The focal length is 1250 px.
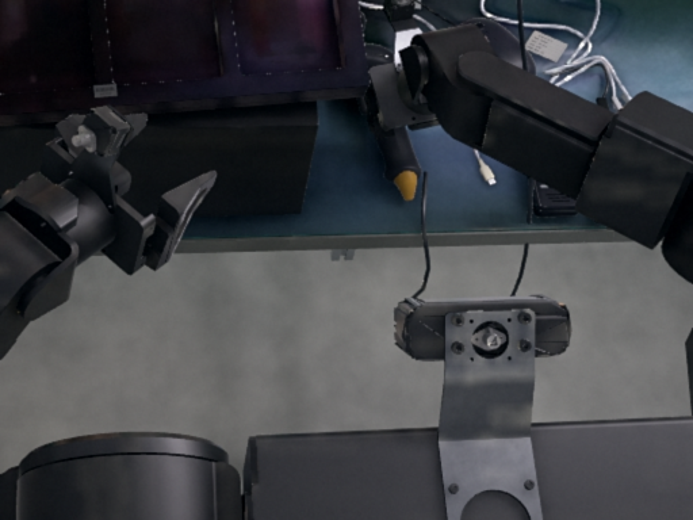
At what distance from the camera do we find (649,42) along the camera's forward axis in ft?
4.995

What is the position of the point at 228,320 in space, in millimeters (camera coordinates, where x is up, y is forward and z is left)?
(-106, 2194, 208)

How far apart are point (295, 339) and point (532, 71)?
2.888 feet

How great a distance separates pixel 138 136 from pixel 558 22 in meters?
0.593

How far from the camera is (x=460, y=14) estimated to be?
59.29 inches

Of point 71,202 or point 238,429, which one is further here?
point 238,429

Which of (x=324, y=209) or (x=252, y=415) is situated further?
(x=252, y=415)

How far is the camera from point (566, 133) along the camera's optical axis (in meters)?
1.080

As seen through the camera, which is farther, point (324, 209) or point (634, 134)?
point (324, 209)

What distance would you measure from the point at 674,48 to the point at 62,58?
763 millimetres

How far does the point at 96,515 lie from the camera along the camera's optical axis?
25.70 inches

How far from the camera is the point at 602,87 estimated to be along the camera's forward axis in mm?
1486

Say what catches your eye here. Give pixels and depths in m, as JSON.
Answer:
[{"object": "handheld barcode scanner", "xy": [401, 165], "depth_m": 1.367}]

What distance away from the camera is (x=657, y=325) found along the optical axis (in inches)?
90.24

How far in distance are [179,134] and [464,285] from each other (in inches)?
46.06

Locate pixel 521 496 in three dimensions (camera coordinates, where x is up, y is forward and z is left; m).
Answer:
(-0.129, 0.681, -0.096)

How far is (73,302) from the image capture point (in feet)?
7.128

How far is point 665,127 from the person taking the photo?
1043mm
